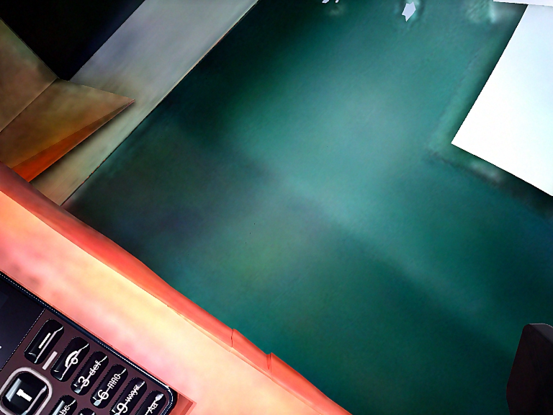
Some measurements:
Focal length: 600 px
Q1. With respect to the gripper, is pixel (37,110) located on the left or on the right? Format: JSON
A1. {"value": "left"}

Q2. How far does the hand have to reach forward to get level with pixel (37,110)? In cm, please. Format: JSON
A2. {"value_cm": 19.0}

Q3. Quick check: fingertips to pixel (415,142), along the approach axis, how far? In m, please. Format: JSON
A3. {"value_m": 0.211}

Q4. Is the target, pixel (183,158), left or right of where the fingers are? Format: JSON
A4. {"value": "left"}

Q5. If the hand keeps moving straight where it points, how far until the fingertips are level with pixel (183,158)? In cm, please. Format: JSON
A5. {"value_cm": 20.7}

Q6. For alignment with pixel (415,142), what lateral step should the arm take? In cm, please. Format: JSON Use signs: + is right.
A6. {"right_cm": 7.2}

